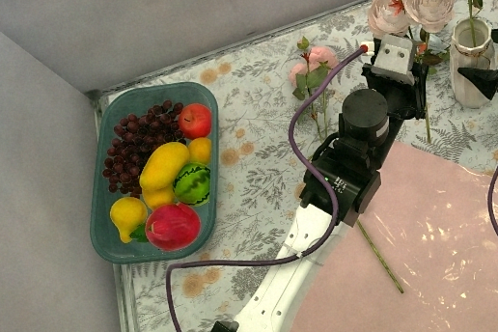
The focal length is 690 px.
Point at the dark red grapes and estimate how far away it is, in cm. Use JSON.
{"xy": [136, 159], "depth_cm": 138.6}
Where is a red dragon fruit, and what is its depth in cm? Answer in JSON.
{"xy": [177, 224], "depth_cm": 131.5}
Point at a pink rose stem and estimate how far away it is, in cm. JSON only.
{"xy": [315, 65], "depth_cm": 145.5}
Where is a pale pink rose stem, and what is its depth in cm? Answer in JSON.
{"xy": [417, 7], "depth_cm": 87.5}
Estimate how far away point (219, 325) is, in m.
0.84
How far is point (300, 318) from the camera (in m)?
1.28
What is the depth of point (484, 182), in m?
1.33
